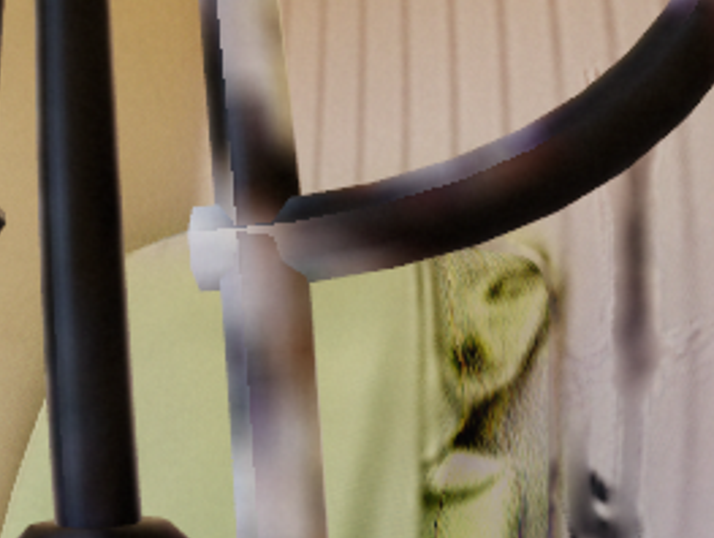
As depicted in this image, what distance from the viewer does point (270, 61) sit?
0.14 m

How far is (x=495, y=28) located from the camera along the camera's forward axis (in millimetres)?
1737

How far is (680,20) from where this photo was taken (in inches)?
5.07

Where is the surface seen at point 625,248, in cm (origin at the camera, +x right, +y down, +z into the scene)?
(50.3, -3.6, 149.1)

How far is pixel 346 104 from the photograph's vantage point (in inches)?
76.61

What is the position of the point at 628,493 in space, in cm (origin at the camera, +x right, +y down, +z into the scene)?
(49.6, 39.0, 139.7)

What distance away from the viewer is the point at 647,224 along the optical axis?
1474mm

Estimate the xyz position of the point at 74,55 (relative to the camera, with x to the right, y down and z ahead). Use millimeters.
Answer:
(-52, -40, 145)

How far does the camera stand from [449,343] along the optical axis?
3.987ft

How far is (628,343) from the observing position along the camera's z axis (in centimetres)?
145.5

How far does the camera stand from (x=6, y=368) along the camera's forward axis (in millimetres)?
1624

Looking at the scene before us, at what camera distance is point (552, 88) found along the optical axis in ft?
5.36
